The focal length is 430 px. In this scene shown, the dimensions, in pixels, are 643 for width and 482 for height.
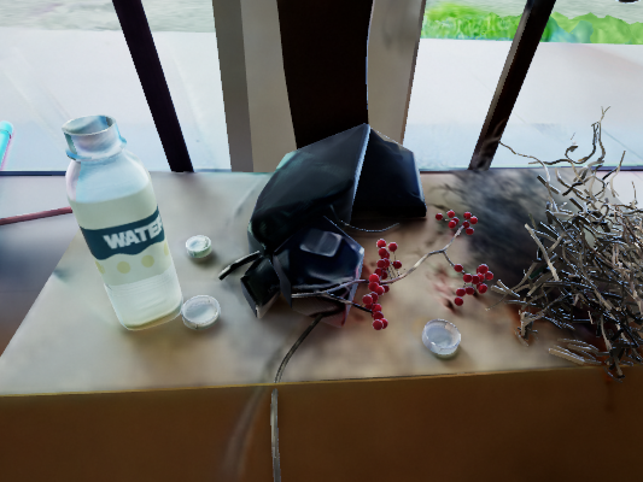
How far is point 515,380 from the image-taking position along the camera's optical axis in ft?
1.309

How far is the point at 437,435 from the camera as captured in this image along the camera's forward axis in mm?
394

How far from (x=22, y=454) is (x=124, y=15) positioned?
48.2 centimetres

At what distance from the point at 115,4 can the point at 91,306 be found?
0.359 metres

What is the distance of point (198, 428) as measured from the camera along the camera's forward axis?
375mm

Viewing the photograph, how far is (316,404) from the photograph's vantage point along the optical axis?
381mm

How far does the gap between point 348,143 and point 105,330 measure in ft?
1.289

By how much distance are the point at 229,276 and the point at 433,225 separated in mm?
277

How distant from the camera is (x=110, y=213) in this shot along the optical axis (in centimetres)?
33.1

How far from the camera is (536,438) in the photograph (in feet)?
1.332

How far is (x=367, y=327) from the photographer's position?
17.22 inches

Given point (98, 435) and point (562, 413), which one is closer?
point (98, 435)

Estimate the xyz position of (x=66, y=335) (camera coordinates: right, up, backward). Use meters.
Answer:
(-0.245, -0.091, -0.417)

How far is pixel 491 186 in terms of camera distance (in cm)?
65.1

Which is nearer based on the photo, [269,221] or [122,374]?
[122,374]

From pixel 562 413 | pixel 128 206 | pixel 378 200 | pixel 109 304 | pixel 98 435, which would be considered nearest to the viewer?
pixel 128 206

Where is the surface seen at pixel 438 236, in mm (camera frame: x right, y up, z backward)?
(154, 6, -558)
